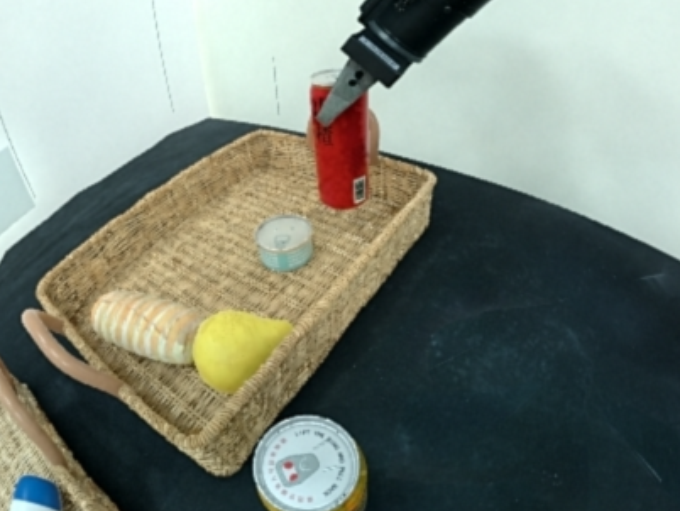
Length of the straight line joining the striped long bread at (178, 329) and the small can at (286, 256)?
13.3 cm
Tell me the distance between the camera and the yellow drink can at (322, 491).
17.2 cm
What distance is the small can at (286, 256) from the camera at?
39.0 cm
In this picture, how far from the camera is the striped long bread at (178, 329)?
30.3 cm
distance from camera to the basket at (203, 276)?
40.6 cm
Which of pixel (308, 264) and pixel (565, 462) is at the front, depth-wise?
pixel (565, 462)
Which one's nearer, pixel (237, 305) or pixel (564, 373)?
pixel (564, 373)
